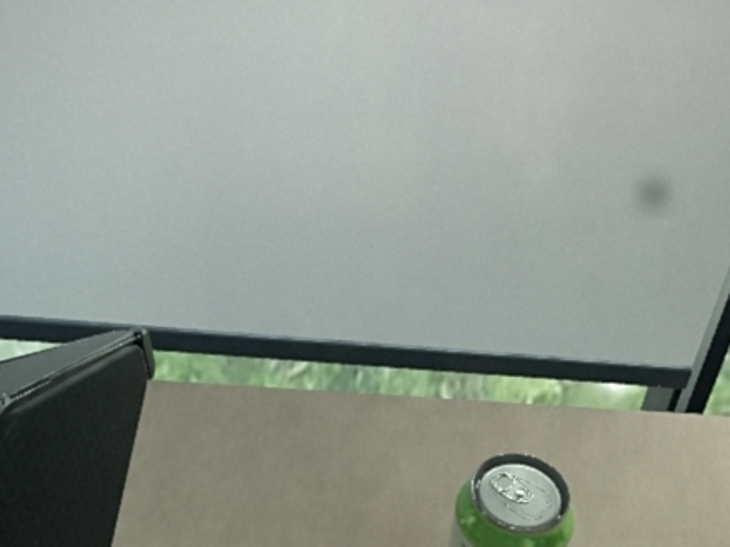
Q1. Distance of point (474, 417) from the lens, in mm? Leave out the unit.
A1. 718

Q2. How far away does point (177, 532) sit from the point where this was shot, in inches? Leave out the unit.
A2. 24.5

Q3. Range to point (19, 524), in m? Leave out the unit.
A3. 0.078

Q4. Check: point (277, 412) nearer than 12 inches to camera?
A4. no

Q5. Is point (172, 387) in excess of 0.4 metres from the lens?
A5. yes

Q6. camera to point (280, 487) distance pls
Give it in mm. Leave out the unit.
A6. 655

